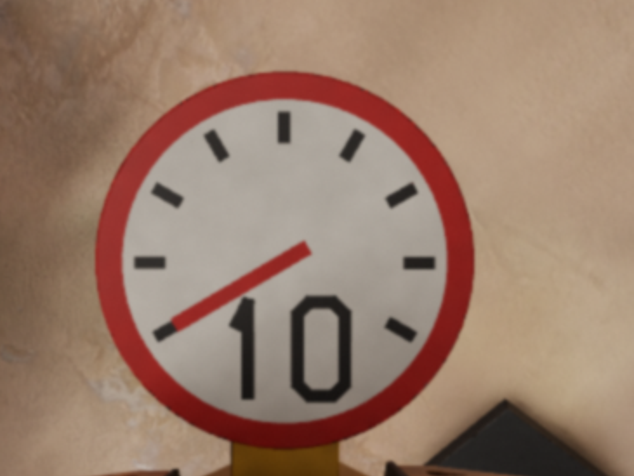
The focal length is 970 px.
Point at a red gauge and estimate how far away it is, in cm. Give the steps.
Position in the image: (351, 238)
Opposite edges: (166, 406), (472, 291)
Size in the image = √((472 − 166)² + (406 − 291)²) = 327 px
Physical size ≈ 4.1 cm
Depth = focal length × physical size ÷ size in the image = 970 × 4.1 ÷ 327 = 12.2 cm
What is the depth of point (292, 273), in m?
0.122
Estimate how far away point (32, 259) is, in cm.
37.9
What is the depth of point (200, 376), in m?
0.123
